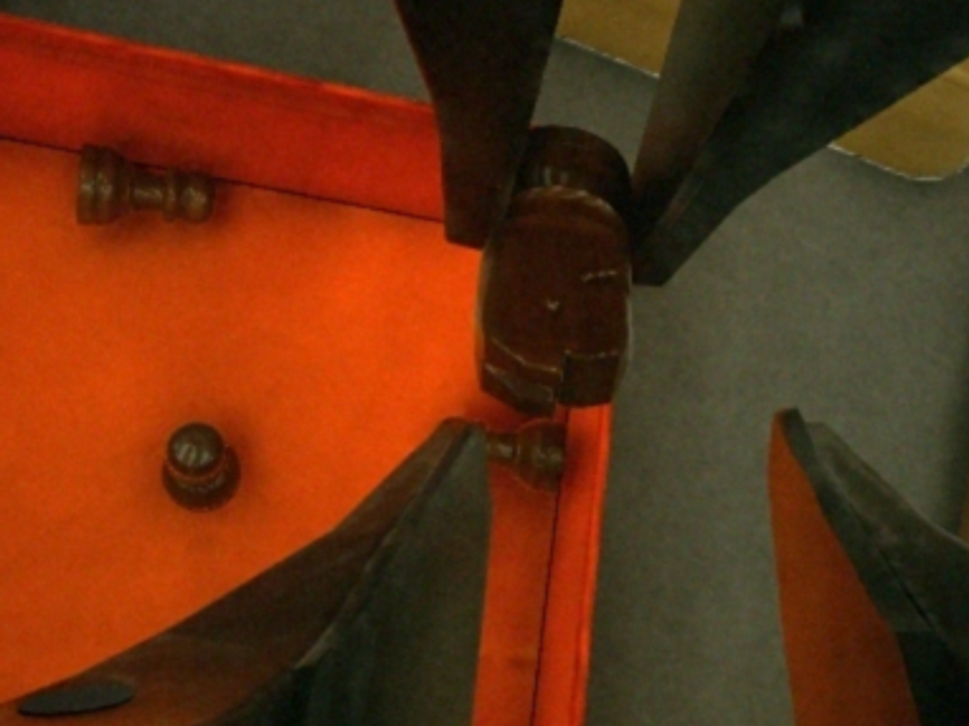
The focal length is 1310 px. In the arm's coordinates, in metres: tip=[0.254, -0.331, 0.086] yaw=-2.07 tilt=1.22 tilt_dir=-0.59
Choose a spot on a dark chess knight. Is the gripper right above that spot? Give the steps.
Dark chess knight: at (559, 211)
Going straight down, the gripper lands at: (462, 581)
Gap right in the image ≈ -0.006 m (measured in the arm's xy plane; from this camera angle, the point appears right of the landing spot)
Gap up in the image ≈ 0.026 m
Image right, in the arm's axes = (cos(yaw), sin(yaw)) = (cos(-2.07), sin(-2.07)) = (-0.479, -0.878)
Image up, in the arm's axes = (-sin(yaw), cos(yaw)) = (0.878, -0.479)
Move = gap right * image right + gap up * image up = -0.006 * (-0.479, -0.878) + 0.026 * (0.878, -0.479) = (0.026, -0.007) m
Goal = tip + move = (0.254, -0.331) + (0.026, -0.007) = (0.280, -0.338) m
Distance to move = sqrt(0.026^2 + (-0.007)^2) = 0.027 m
Lined up (within 0.02 m)? 0.027 >= 0.02, so no
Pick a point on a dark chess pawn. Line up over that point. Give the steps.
Dark chess pawn: at (541, 450)
Going straight down, the gripper lands at: (462, 581)
Gap right in the image ≈ 0.013 m
Gap up in the image ≈ 0.026 m
Image right, in the arm's axes = (cos(yaw), sin(yaw)) = (cos(-2.07), sin(-2.07)) = (-0.479, -0.878)
Image up, in the arm's axes = (-sin(yaw), cos(yaw)) = (0.878, -0.479)
Move = gap right * image right + gap up * image up = 0.013 * (-0.479, -0.878) + 0.026 * (0.878, -0.479) = (0.017, -0.024) m
Goal = tip + move = (0.254, -0.331) + (0.017, -0.024) = (0.271, -0.355) m
Distance to move = sqrt(0.017^2 + (-0.024)^2) = 0.029 m
Lined up before the move (within 0.02 m)? 0.029 >= 0.02, so no
